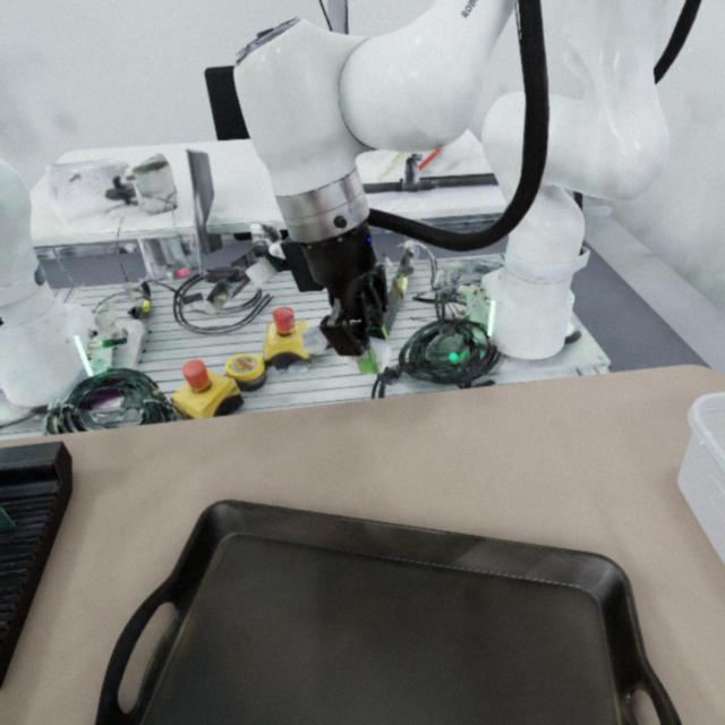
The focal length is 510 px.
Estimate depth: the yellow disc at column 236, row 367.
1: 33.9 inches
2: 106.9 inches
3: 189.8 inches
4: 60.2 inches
1
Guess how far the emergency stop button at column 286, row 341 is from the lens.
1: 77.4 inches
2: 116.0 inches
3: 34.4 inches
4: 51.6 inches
3
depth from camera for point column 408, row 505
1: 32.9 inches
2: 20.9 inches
2
